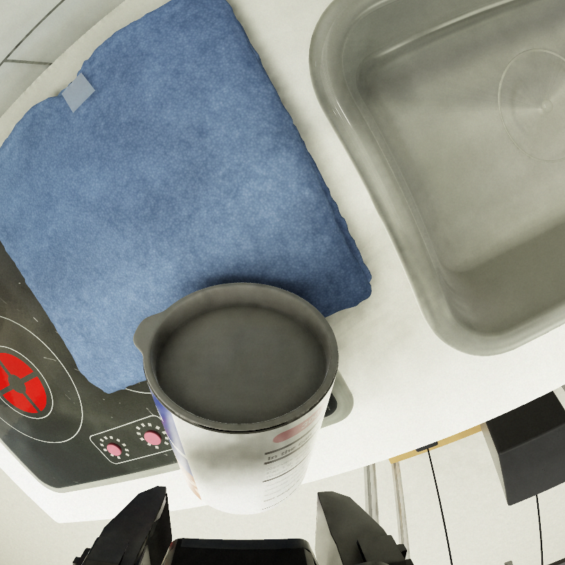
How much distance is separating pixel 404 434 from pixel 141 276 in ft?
0.540

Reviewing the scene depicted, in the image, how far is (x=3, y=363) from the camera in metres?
0.219

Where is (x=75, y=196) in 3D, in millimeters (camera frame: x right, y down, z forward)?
(-88, -38, 155)

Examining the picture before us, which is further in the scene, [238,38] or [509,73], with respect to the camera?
[509,73]

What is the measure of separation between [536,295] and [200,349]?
167mm

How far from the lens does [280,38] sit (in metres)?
0.141

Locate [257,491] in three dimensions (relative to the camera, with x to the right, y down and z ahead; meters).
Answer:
(-0.008, 0.080, 0.139)

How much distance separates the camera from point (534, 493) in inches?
26.66

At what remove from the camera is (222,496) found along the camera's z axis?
0.143 metres

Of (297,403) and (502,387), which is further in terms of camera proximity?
(502,387)

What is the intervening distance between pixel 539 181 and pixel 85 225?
247 millimetres

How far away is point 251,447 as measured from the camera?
0.113 metres

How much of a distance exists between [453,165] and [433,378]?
0.385 feet

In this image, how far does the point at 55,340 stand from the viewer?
0.205 meters

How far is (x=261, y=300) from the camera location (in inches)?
6.17

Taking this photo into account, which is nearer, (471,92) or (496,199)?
(471,92)

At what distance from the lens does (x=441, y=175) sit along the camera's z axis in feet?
0.695
